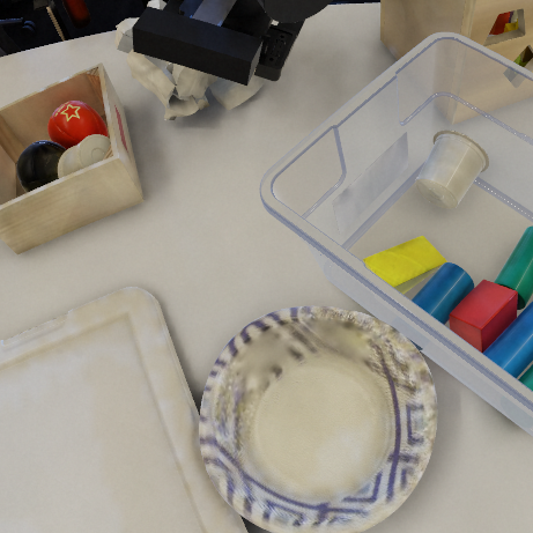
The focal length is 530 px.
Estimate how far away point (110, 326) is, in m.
0.375
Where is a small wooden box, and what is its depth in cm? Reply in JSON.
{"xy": [26, 221], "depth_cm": 39.6}
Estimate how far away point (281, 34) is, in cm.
41.9
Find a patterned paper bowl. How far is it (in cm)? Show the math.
Pixel: (290, 451)
Opposite edges: (198, 423), (436, 423)
Apparent span = 436 - 198 = 238 px
True span ≈ 14.5 cm
Depth = focal length * true span / apparent span = 530 * 14.5 / 238 = 32.3 cm
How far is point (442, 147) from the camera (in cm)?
39.7
